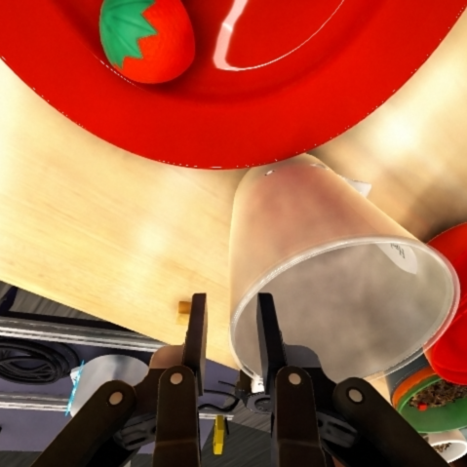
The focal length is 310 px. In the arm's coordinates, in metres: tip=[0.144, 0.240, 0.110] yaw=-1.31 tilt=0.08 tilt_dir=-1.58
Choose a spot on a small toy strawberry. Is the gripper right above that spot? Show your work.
Small toy strawberry: at (149, 46)
Spot straight below the gripper: (228, 278)
Gap right in the picture ≈ -0.031 m
Gap up in the picture ≈ 0.104 m
Picture right, in the arm's axes = (cos(yaw), sin(yaw)) = (cos(-1.31), sin(-1.31)) = (0.258, -0.966)
Picture up, in the arm's axes = (-sin(yaw), cos(yaw)) = (0.966, 0.258)
Move = gap right * picture right + gap up * picture up = -0.031 * (0.258, -0.966) + 0.104 * (0.966, 0.258) = (0.092, 0.057) m
Target = tip + move = (0.144, 0.240) + (0.092, 0.057) = (0.236, 0.297) m
Length of the move = sqrt(0.092^2 + 0.057^2) = 0.108 m
Lined up (within 0.02 m)? 0.108 >= 0.02, so no
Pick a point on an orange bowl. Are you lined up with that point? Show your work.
Orange bowl: at (428, 373)
Spot straight below the gripper: (228, 278)
Gap right in the picture ≈ 0.192 m
Gap up in the picture ≈ -0.159 m
Picture right, in the arm's axes = (cos(yaw), sin(yaw)) = (cos(-1.31), sin(-1.31)) = (0.258, -0.966)
Picture up, in the arm's axes = (-sin(yaw), cos(yaw)) = (0.966, 0.258)
Move = gap right * picture right + gap up * picture up = 0.192 * (0.258, -0.966) + (-0.159) * (0.966, 0.258) = (-0.104, -0.226) m
Target = tip + move = (0.144, 0.240) + (-0.104, -0.226) = (0.040, 0.014) m
Length of the move = sqrt((-0.104)^2 + (-0.226)^2) = 0.249 m
Lined up (within 0.02 m)? 0.249 >= 0.02, so no
